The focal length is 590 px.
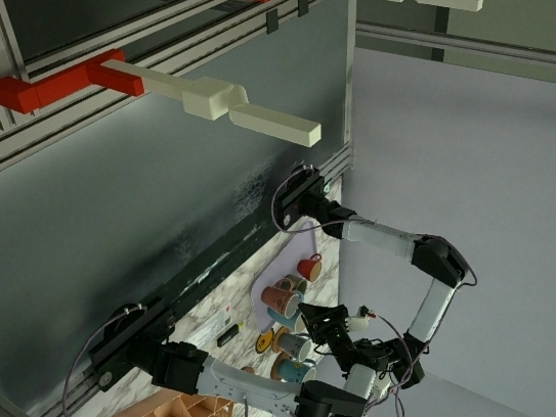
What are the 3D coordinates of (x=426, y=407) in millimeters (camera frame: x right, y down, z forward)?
(505, 678, 1972)

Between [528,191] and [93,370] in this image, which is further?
[528,191]

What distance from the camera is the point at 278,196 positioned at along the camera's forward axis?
1.50 meters

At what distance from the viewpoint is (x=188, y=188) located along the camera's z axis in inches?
47.15

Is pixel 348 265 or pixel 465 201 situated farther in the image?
pixel 348 265

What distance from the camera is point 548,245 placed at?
1.57 meters

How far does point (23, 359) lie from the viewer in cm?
97.9

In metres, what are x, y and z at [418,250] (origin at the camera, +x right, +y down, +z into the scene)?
(0.332, 0.100, 1.377)

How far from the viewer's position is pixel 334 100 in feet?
5.23

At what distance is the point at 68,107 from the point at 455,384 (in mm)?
1671

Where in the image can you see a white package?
(225, 319)

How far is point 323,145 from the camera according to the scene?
5.322 feet

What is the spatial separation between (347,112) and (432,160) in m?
0.28

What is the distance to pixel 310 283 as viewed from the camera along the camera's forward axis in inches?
72.50

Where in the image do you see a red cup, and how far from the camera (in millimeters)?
(310,267), 1679 millimeters

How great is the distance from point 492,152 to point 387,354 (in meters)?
0.60

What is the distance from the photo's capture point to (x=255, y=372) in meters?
1.71

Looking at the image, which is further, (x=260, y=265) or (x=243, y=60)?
(x=260, y=265)

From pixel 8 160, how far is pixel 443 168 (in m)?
1.15
